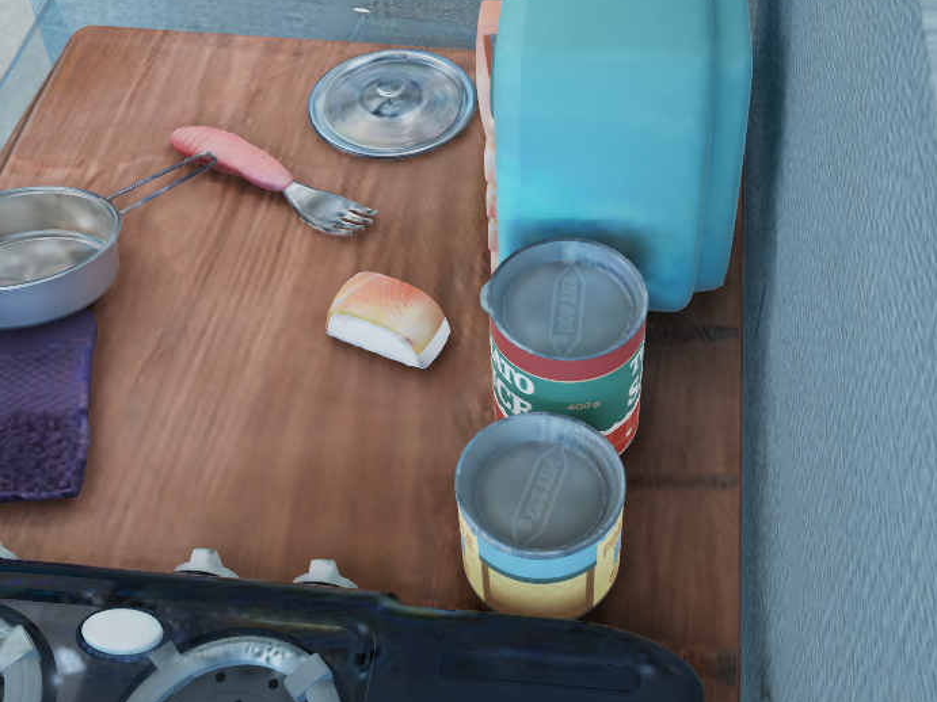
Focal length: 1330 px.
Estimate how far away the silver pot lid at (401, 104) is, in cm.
76.0
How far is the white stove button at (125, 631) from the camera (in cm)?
49.3
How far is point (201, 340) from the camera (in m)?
0.646
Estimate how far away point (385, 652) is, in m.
0.487
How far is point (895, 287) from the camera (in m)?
0.307
